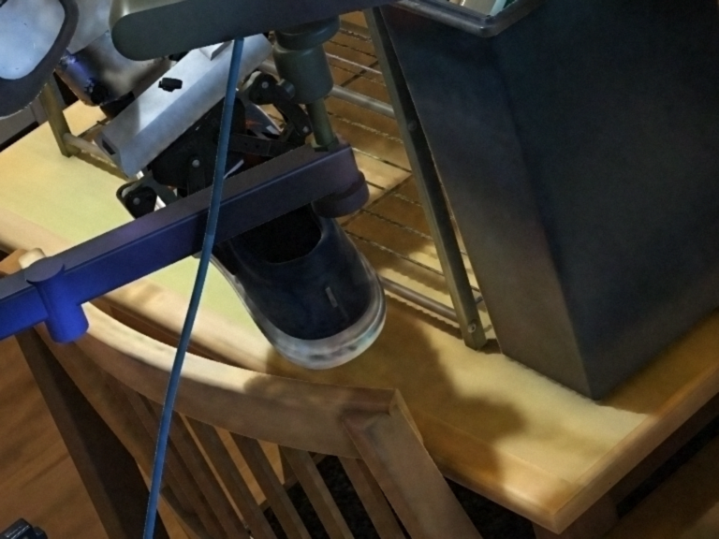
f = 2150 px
From where the picture was taken, the spot at x=26, y=342 is about 2.28 m away.
The distance from the camera to the grey metal shoe rack located at x=462, y=305 is 1.72 m.
The distance from the camera to the spot at x=156, y=277 comes out to 1.96 m.
Between the spot at x=673, y=225 and the spot at x=100, y=400, the lens is nearest to the spot at x=673, y=225.
Relative to the camera, the spot at x=209, y=537 is deeper than the spot at x=535, y=414 by 0.29 m.
The estimated depth of the spot at x=342, y=261 from the camera is 1.54 m.
